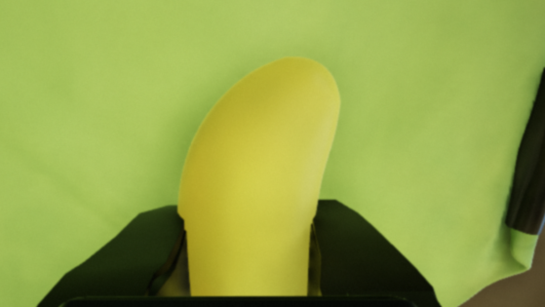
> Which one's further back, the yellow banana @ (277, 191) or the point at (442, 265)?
point at (442, 265)
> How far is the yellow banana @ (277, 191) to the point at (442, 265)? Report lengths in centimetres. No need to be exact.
9
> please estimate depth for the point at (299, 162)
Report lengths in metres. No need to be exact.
0.08
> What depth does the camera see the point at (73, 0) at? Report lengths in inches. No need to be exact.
4
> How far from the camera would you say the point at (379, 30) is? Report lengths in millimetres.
115
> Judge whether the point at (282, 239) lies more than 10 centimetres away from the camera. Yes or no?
no
